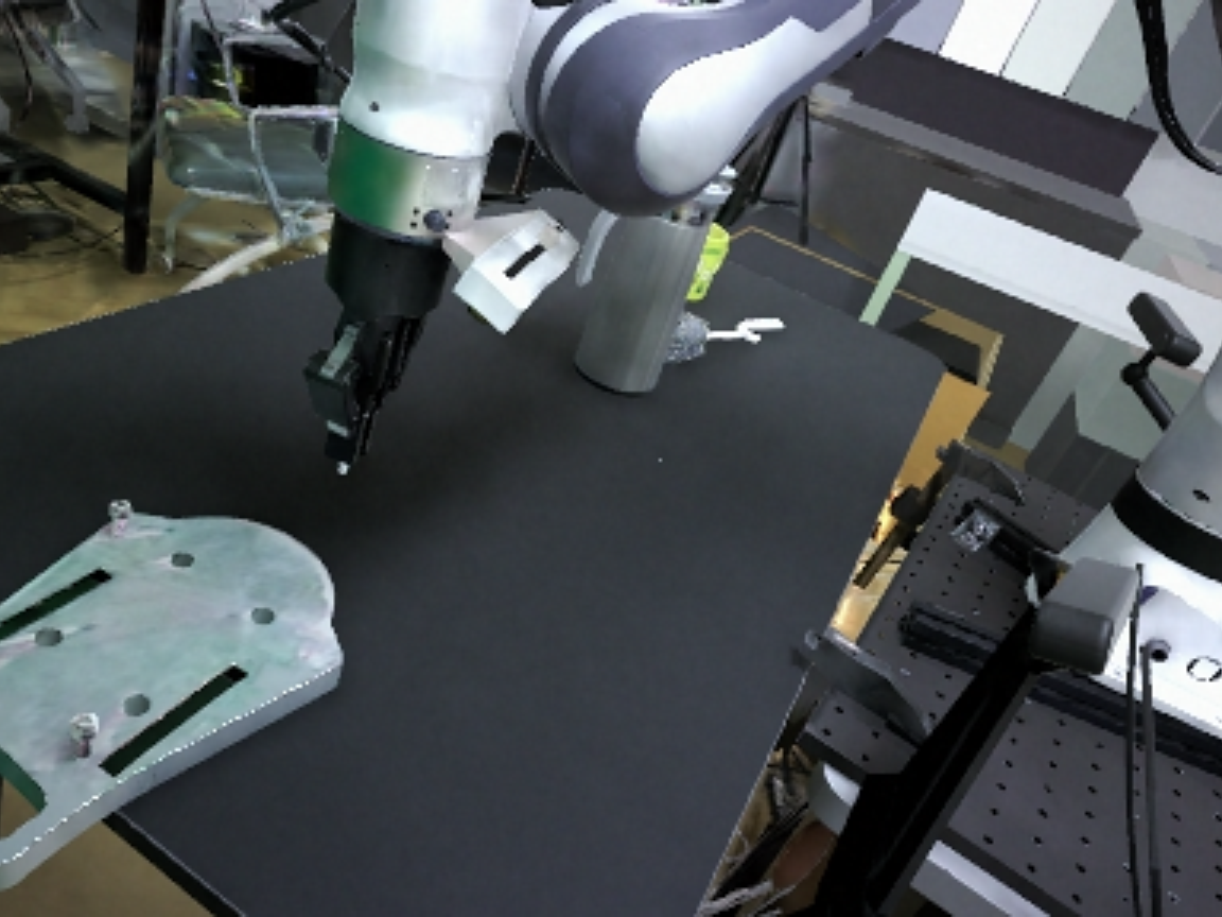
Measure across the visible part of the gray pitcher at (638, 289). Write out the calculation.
Real span: about 8.7 cm
Edges: (605, 277), (683, 306)
Apparent span = sqrt((683 - 605)^2 + (306 - 277)^2) = 83 px
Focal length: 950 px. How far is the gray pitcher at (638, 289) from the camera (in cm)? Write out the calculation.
Distance = focal length * real span / apparent span = 950 * 8.7 / 83 = 99.6 cm
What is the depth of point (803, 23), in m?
0.477
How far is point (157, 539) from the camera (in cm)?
63.0
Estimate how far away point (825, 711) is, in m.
0.703
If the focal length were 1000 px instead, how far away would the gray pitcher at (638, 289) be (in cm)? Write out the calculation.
Distance = focal length * real span / apparent span = 1000 * 8.7 / 83 = 104.8 cm
